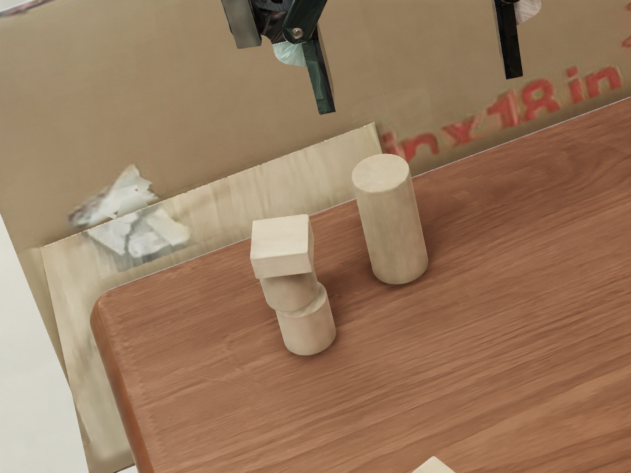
depth to the wooden cylinder at (398, 226) (m)	0.84
camera depth of the block at (284, 236) (m)	0.79
point-to-point distance the wooden cylinder at (398, 226)–the point at (236, 115) (m)	0.13
direct distance the point at (81, 296)–the block at (284, 236) (m)	0.18
the point at (310, 351) distance from lens (m)	0.83
the point at (304, 354) distance from viewpoint (m)	0.83
the point at (168, 105) depth (from camera) (m)	0.89
the point at (28, 279) range from camera (m)	0.91
